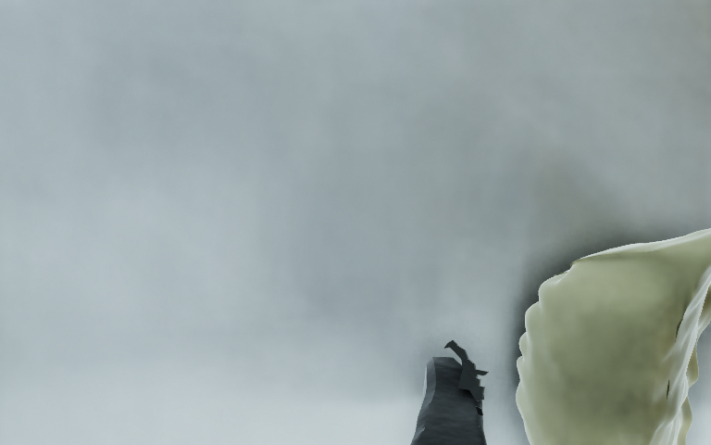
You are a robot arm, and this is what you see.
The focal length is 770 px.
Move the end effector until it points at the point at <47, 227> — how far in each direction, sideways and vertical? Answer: Left: 9.3 centimeters; up: 2.2 centimeters
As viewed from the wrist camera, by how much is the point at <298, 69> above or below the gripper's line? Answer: Up: 4.7 centimeters
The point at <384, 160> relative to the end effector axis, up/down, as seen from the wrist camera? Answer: Up: 3.3 centimeters
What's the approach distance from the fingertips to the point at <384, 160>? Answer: Around 1.9 centimeters
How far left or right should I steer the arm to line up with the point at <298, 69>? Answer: Left: 5.2 centimeters
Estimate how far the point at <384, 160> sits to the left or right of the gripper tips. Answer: Left: 3.8 centimeters
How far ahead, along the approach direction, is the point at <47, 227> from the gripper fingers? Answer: Around 1.7 centimeters
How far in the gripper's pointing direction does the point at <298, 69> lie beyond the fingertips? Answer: Around 2.2 centimeters
